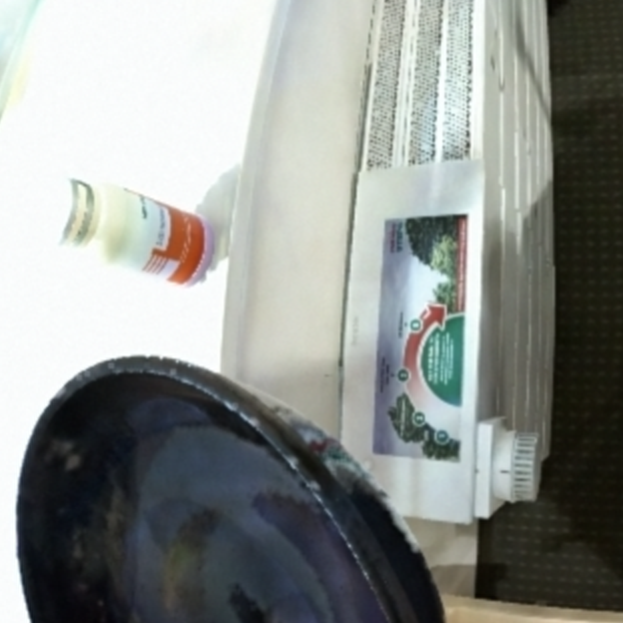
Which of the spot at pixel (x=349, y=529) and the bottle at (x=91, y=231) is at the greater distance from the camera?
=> bottle at (x=91, y=231)
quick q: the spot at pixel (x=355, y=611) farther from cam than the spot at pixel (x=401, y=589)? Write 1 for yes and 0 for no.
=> 1
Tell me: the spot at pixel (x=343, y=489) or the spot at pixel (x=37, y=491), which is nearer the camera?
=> spot at pixel (x=343, y=489)
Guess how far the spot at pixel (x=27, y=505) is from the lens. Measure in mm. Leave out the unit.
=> 191
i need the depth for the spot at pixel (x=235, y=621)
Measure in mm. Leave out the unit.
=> 195
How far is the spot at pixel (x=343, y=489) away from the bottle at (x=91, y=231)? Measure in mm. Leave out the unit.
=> 210
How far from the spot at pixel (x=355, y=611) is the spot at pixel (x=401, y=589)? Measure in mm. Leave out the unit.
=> 72
